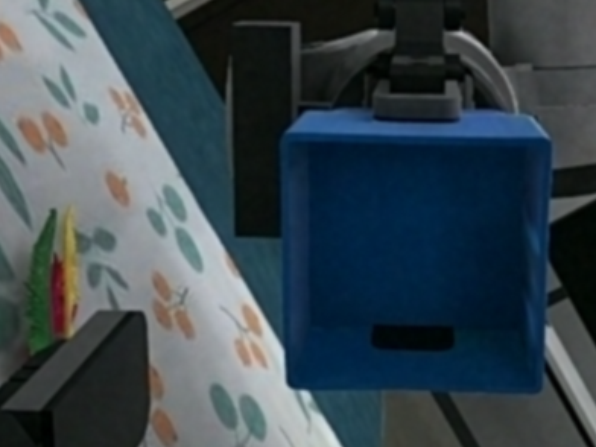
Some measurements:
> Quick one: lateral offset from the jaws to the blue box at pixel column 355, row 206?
left by 1.5cm
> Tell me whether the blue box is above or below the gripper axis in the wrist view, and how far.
up by 0.4cm
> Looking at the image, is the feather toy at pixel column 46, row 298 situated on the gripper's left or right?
left
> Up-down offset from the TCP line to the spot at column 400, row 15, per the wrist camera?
up by 5.3cm
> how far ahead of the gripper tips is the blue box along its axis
8.7cm
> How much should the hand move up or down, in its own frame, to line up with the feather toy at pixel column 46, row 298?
down by 7.3cm
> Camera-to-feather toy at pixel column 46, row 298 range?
38.4cm
